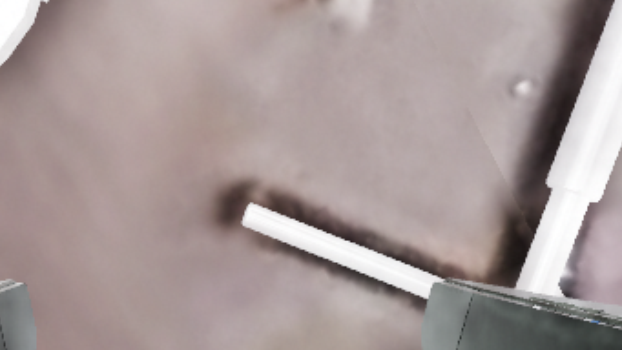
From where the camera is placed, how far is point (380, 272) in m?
0.252

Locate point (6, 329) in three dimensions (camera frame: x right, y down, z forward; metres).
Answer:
(-0.037, 0.019, 0.108)

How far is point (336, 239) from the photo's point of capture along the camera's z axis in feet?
0.825

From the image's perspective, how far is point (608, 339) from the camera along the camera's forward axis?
76 mm

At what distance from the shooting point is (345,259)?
251 millimetres

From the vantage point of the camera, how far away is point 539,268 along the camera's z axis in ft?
0.825

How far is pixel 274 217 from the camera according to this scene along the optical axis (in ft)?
0.816

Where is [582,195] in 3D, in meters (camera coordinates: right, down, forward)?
(0.072, 0.006, 0.250)

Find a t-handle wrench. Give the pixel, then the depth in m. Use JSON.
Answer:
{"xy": [584, 150], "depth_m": 0.249}

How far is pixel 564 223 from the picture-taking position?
251 millimetres

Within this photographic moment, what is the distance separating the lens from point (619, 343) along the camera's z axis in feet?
0.244

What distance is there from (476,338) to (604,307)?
0.023m
